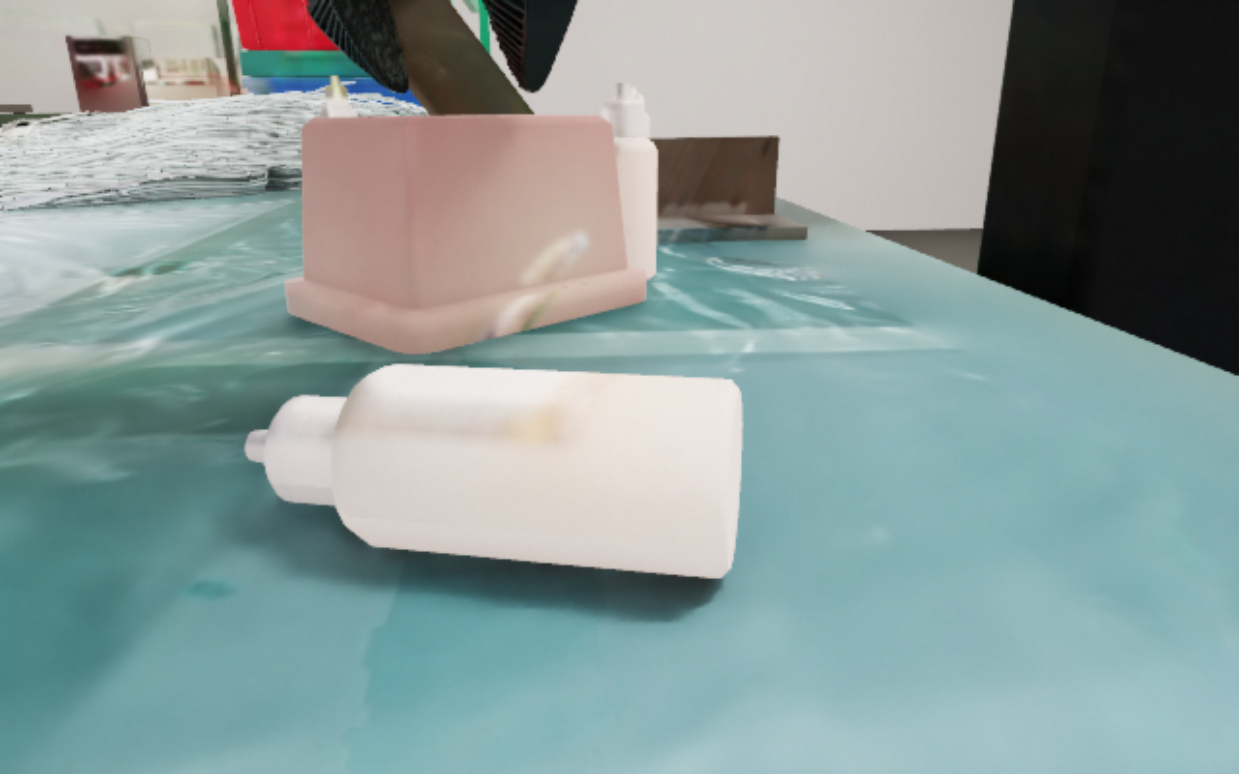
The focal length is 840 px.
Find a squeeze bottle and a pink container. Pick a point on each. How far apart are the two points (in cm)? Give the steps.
Squeeze bottle: at (413, 453), depth ~ 15.7 cm
Pink container: at (453, 209), depth ~ 32.0 cm
Difference in the image plane ~ 8.4 cm
Depth difference = 32.0 - 15.7 = 16.3 cm
Straight-line distance = sqrt(difference in the image plane**2 + depth difference**2) = sqrt(8.4**2 + 16.3**2) = 18.3 cm
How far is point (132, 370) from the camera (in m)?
0.30
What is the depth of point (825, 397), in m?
0.27
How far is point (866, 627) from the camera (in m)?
0.15
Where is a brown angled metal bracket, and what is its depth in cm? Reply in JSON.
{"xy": [703, 209], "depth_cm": 62.6}
